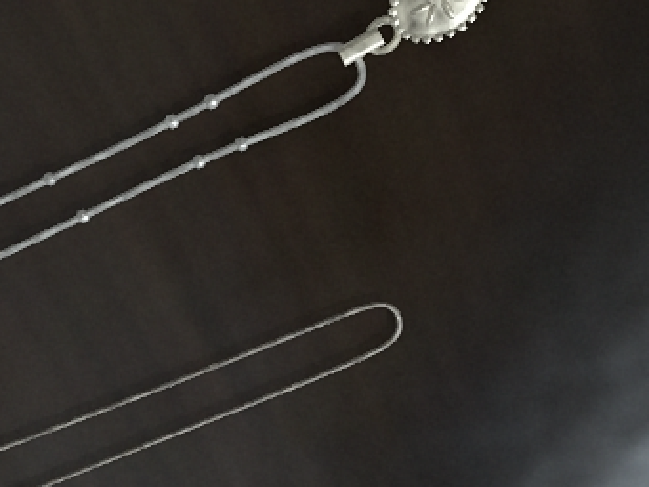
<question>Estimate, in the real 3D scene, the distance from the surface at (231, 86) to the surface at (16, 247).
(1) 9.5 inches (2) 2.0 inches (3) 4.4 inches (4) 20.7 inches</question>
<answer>(2)</answer>
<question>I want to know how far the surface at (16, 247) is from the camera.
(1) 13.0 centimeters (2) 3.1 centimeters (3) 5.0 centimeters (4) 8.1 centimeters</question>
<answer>(1)</answer>
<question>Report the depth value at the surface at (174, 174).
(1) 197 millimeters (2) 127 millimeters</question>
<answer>(2)</answer>
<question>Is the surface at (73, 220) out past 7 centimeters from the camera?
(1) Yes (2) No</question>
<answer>(1)</answer>
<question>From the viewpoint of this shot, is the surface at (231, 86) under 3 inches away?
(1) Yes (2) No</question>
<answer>(2)</answer>
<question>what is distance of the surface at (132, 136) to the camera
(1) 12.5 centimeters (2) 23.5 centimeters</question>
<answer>(1)</answer>
